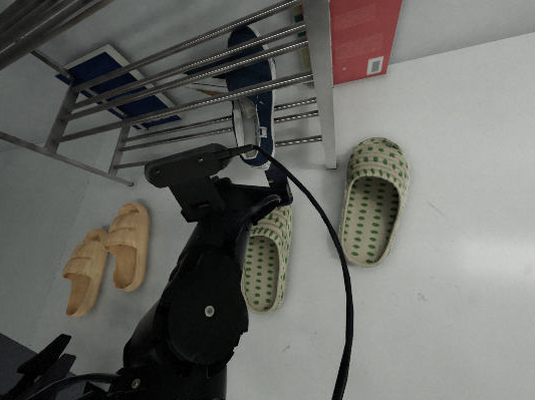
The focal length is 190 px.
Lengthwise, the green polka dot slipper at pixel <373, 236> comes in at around 0.251 meters.
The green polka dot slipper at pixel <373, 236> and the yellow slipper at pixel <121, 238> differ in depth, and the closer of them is the green polka dot slipper.
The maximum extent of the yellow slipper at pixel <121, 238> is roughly 0.249 meters.
